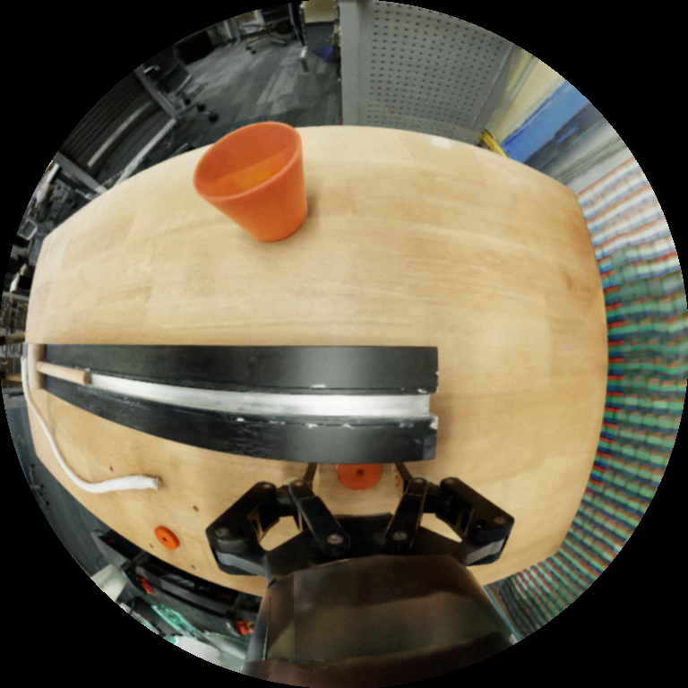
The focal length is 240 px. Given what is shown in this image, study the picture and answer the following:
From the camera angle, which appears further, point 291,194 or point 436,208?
point 436,208

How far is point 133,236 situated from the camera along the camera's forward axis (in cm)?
19.8

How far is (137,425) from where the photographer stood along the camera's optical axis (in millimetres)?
128

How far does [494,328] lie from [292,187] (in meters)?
0.200

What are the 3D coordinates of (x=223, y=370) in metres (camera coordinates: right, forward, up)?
(-0.071, 0.128, -0.016)

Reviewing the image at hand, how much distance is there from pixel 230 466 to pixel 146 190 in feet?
1.224

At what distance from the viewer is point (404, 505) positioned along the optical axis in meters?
0.094

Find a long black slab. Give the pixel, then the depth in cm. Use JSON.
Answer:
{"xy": [202, 409], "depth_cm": 12.7}

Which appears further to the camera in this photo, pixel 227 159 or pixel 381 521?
pixel 227 159

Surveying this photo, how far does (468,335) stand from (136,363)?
0.269m

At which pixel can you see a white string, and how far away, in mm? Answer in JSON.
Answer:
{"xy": [144, 484], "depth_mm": 167}

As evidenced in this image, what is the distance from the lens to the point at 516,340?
7.31 inches

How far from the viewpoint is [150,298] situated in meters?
0.192

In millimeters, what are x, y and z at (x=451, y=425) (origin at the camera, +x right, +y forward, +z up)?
(93, 183, -71)

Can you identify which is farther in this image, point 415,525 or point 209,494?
point 209,494

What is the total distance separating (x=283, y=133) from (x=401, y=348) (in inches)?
6.70

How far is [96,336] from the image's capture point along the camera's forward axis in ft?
0.628

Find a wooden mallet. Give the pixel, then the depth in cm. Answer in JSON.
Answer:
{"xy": [75, 374], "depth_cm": 12.7}

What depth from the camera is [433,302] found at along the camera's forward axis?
0.618 feet

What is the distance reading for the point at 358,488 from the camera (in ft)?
0.561

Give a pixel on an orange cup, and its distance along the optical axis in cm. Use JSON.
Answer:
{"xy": [270, 184], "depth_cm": 11.1}
